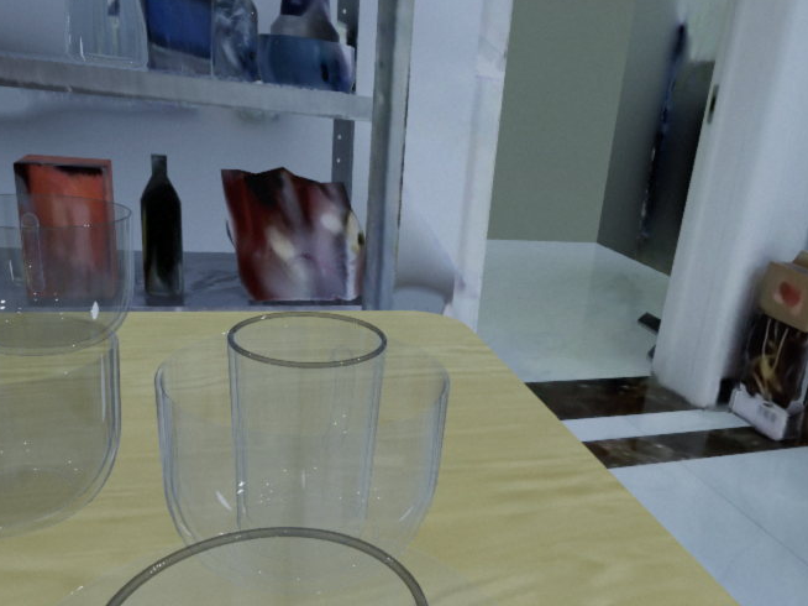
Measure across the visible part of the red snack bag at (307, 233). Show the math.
True size ≈ 22.7 cm
Opposite edges: (227, 233), (363, 233)
Apparent size = 363 - 227 = 136 px
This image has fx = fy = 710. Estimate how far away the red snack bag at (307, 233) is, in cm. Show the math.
Distance from the camera = focal length · true size / apparent size = 710 · 22.7 / 136 = 118.5 cm
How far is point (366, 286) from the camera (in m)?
1.255
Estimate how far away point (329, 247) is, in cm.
124.5
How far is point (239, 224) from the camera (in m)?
1.186
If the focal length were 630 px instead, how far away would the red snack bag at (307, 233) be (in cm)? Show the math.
Distance from the camera = focal length · true size / apparent size = 630 · 22.7 / 136 = 105.2 cm
